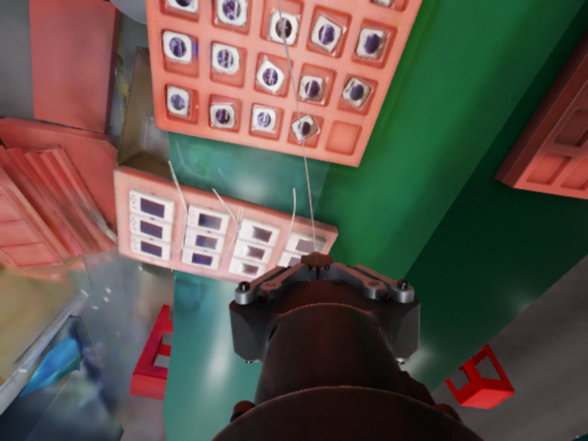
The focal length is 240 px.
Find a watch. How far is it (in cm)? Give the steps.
Position in the image: (308, 93)
Opposite edges: (299, 85), (327, 90)
Size in pixels = √((327 - 299)² + (90 - 85)²) = 28 px
Actual size ≈ 4.8 cm
Depth = focal length × actual size / size in pixels = 240 × 4.8 / 28 = 41.1 cm
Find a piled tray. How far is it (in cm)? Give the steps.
Position in the image: (68, 188)
Opposite edges: (44, 152), (107, 251)
Size in pixels = √((107 - 44)² + (251 - 152)²) = 117 px
Actual size ≈ 55.5 cm
Depth = focal length × actual size / size in pixels = 240 × 55.5 / 117 = 113.8 cm
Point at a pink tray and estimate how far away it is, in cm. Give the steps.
Position in the image: (209, 223)
Opposite edges: (115, 204), (329, 250)
Size in pixels = √((329 - 115)² + (250 - 204)²) = 219 px
Actual size ≈ 48.1 cm
Depth = focal length × actual size / size in pixels = 240 × 48.1 / 219 = 52.7 cm
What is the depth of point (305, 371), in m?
0.061
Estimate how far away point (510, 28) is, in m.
0.392
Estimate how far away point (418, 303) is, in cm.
11.2
